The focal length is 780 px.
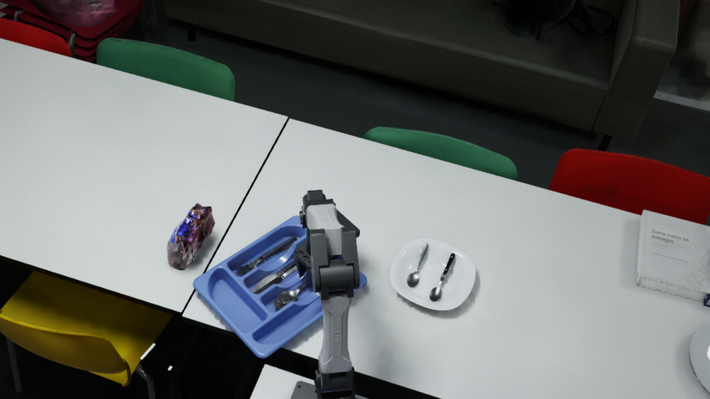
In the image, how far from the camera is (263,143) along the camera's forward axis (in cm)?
231.2

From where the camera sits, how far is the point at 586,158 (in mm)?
2361

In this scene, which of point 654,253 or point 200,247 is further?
point 654,253

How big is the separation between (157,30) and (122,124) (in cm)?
110.1

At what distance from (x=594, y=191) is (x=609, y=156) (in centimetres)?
12.9

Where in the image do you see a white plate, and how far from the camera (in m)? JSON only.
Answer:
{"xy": [451, 285], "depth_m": 2.023}

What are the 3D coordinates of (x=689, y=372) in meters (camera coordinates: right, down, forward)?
(0.821, 0.425, 1.910)

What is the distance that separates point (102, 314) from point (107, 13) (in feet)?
4.057

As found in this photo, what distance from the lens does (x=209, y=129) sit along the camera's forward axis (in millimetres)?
2331

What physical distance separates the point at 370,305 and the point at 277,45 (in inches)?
72.13

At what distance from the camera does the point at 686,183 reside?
7.701 feet

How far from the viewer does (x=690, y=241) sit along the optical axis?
213.0 cm

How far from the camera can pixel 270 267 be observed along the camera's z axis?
6.595 ft

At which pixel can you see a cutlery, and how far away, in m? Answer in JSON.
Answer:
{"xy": [293, 294], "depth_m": 1.961}

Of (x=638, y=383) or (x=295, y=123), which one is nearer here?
(x=638, y=383)

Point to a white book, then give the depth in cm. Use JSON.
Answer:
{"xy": [661, 245], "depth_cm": 211.4}

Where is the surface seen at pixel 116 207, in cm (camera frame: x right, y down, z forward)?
(-64.9, 2.2, 211.4)

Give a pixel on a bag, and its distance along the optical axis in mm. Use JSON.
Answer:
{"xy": [195, 231], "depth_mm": 1921}

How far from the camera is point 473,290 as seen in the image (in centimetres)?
202.1

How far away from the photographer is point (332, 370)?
5.396ft

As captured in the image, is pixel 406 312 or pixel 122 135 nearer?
pixel 406 312
